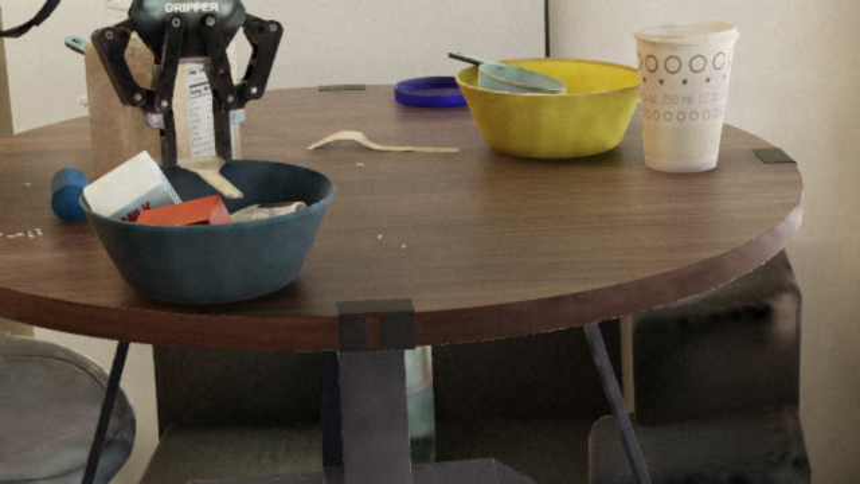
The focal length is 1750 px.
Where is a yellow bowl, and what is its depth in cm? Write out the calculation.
Position in the image: (559, 121)
Opposite edges: (469, 108), (635, 108)
Apparent size = 635 - 469 = 166 px
True size ≈ 14.8 cm
Depth = focal length * true size / apparent size = 1750 * 14.8 / 166 = 156.0 cm
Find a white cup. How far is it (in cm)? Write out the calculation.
Position in the image: (700, 62)
Opposite edges: (685, 21), (685, 171)
Apparent size = 171 - 21 = 150 px
True size ≈ 13.7 cm
Depth = focal length * true size / apparent size = 1750 * 13.7 / 150 = 159.8 cm
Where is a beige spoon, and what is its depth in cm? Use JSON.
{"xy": [198, 167], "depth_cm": 126.0}
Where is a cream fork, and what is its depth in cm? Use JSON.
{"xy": [358, 136], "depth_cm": 160.7}
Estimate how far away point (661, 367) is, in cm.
218.5
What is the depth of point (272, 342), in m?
1.17
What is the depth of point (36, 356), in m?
2.93
